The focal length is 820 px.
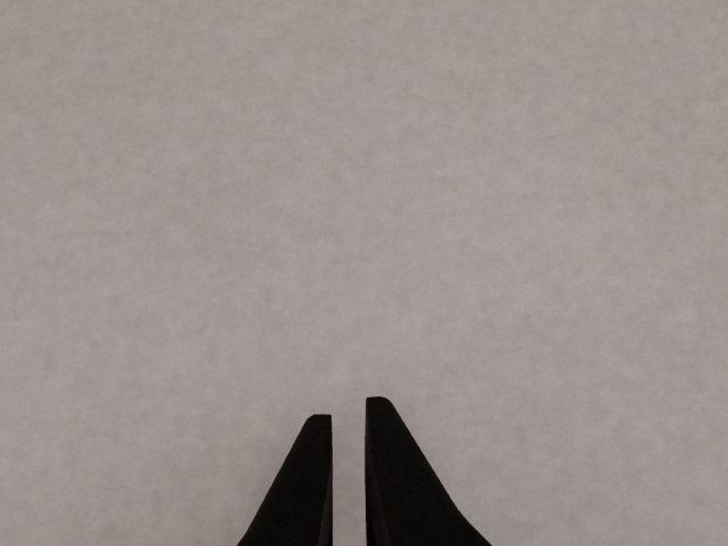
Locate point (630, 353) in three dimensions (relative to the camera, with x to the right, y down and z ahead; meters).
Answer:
(0.048, 0.014, 0.148)

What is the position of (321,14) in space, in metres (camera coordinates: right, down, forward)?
(-0.009, -0.052, 0.167)

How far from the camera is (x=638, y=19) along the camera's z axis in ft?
0.558

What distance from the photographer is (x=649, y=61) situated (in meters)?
0.167

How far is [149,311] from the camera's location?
148mm

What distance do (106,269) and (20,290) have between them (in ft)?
0.052

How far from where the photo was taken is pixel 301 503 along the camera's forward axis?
0.290 feet

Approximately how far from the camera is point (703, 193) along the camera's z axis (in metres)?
0.157

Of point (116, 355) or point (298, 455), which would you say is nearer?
point (298, 455)

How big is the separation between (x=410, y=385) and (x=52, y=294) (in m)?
0.067

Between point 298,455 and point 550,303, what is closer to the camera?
point 298,455

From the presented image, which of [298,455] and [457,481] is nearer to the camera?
[298,455]

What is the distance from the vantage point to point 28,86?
6.32 inches

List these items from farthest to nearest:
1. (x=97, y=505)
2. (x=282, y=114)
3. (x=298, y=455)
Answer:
(x=282, y=114) > (x=97, y=505) > (x=298, y=455)

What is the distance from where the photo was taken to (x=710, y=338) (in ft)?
0.488

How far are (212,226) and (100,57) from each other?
4.2cm

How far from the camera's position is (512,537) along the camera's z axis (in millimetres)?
139

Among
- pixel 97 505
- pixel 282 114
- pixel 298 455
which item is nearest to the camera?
pixel 298 455

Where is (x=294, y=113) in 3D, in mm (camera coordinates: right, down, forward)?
(-14, -31, 160)

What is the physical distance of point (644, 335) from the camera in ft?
0.489

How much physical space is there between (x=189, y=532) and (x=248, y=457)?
0.052 feet

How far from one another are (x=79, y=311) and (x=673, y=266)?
0.357 feet

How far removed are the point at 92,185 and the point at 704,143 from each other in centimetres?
11.8
